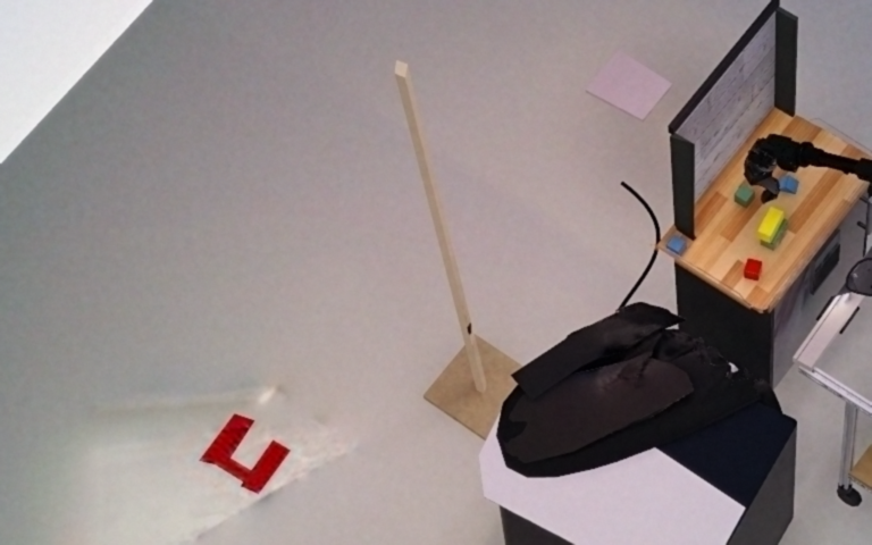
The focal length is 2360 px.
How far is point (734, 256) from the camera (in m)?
4.527
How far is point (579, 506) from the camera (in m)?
4.382
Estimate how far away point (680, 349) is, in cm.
445.5
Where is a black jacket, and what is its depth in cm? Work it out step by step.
Location: (625, 371)
Edges: (499, 420), (719, 354)
Size in pixels = √((719 − 499)² + (420 − 354)²) = 230 px
Actual size ≈ 43.3 cm
Depth = focal length × actual size / size in pixels = 2360 × 43.3 / 230 = 444.3 cm
